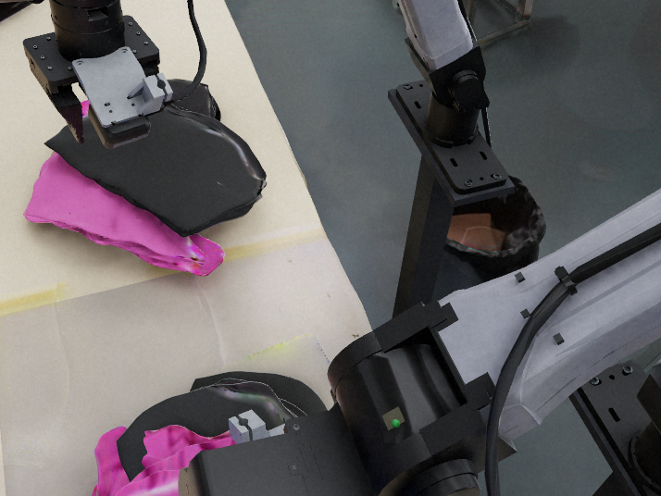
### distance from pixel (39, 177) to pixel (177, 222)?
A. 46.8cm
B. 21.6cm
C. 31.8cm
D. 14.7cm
B

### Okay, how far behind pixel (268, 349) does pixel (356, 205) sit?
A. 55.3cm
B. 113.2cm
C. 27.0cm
B

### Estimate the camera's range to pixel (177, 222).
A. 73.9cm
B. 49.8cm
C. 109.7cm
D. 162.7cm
A

